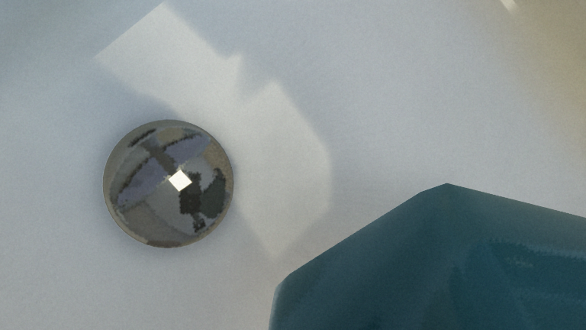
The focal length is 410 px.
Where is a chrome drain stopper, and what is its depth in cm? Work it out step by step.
Pixel: (184, 164)
Endpoints: (122, 229), (214, 137)
Apparent size = √((214 − 122)² + (229 − 137)²) = 130 px
Real size ≈ 6.7 cm
Distance from the camera = focal length × real size / apparent size = 410 × 6.7 / 130 = 21.1 cm
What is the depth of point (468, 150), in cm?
22.8
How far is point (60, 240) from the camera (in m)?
0.217
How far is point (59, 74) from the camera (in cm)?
20.9
